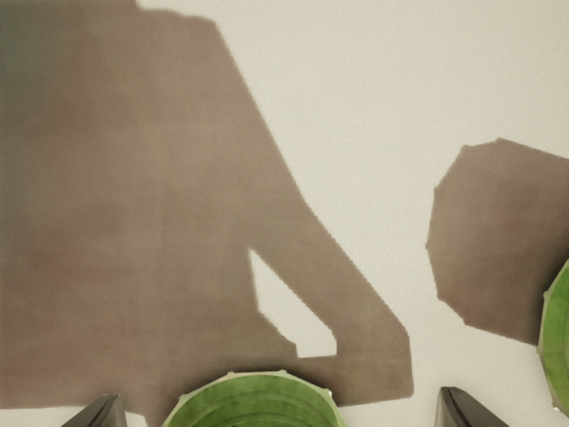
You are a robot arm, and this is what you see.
- the spot at pixel (x=472, y=190) range from camera: 3.9 inches
- Euclidean the spot at pixel (x=390, y=417)–the spot at pixel (x=472, y=190): 1.8 inches
- the spot at pixel (x=142, y=173) depth estimate: 3.9 inches
- camera depth of the spot at pixel (x=266, y=351): 4.2 inches
- the spot at pixel (x=342, y=175) z-depth: 3.9 inches
